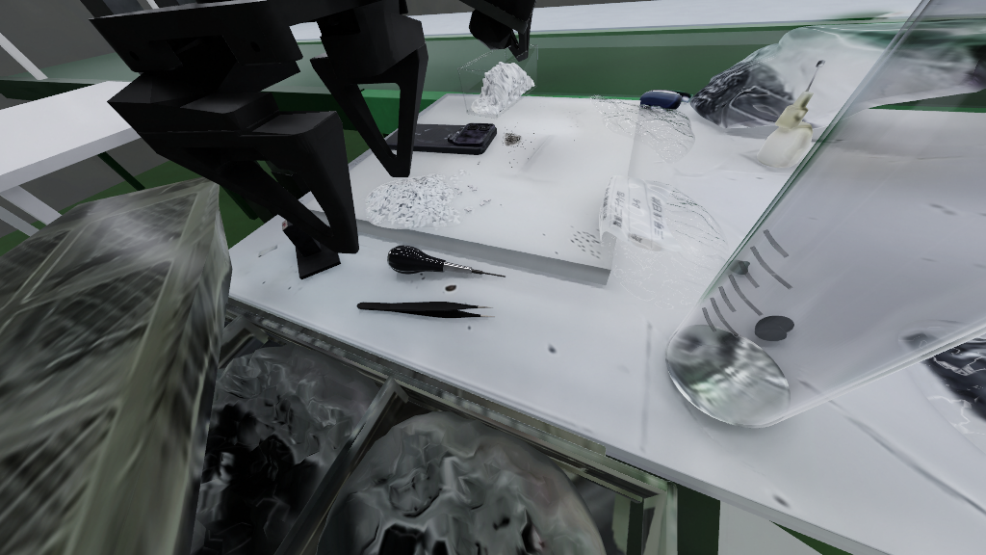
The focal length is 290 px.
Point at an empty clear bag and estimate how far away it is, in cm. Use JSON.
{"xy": [663, 135], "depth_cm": 39.4}
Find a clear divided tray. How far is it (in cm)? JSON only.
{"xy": [611, 484], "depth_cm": 12.3}
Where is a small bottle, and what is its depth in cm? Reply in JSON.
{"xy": [775, 145], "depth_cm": 34.7}
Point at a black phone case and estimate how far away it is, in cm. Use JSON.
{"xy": [465, 144], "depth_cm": 40.2}
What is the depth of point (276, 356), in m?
0.169
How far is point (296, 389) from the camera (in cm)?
14.8
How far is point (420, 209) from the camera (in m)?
0.317
